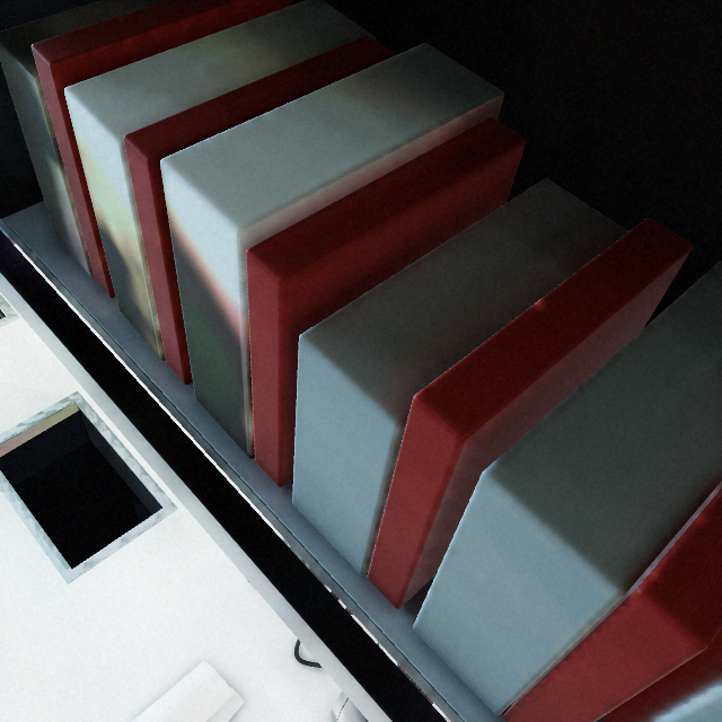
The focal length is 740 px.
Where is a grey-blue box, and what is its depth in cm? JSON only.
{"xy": [644, 452], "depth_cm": 25.1}
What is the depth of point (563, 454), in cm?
24.8
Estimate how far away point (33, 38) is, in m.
0.393
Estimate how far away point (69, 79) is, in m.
0.358
